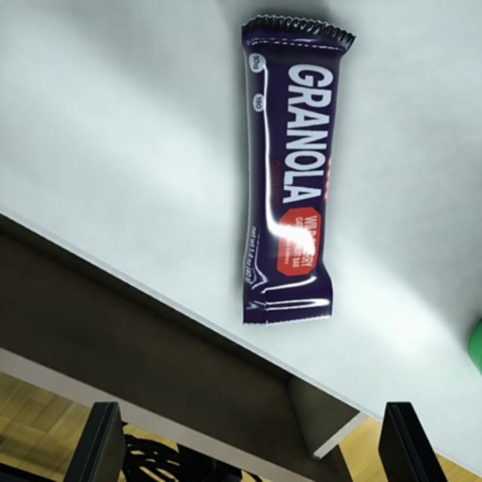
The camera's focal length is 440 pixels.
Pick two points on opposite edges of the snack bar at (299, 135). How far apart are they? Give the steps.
Physical size ≈ 13.9 cm
Endpoints: (299, 19), (299, 321)
Size in pixels = 321 - 19 = 302 px
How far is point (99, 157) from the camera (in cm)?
19.0
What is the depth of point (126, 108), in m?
0.182
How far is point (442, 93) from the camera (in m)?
0.199
